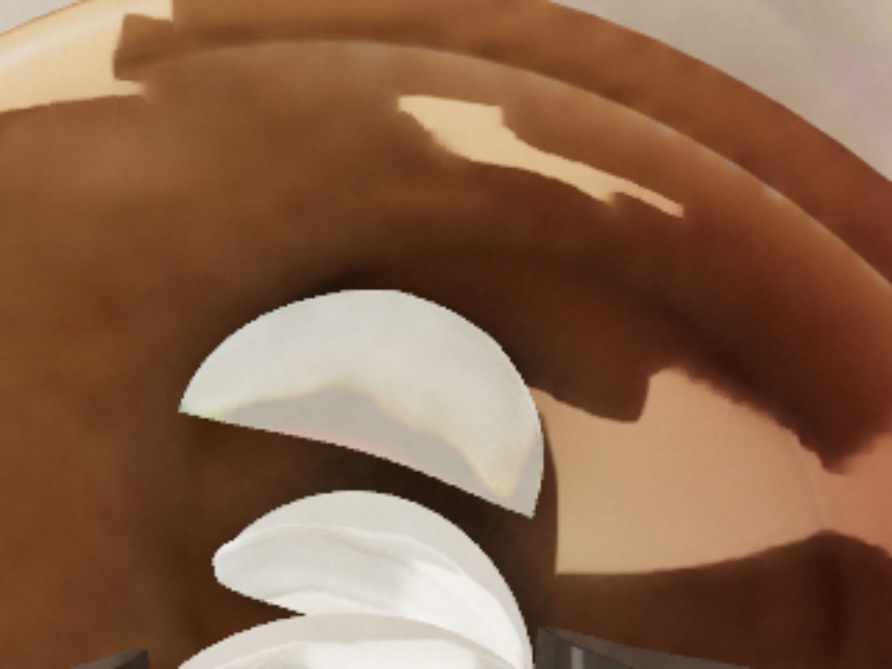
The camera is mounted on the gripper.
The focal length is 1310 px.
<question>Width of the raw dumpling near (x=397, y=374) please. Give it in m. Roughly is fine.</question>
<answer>About 0.03 m</answer>
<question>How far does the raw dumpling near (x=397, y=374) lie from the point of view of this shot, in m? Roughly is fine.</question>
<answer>About 0.22 m</answer>
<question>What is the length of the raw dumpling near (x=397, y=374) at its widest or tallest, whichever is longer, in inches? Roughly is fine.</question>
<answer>About 2 in</answer>
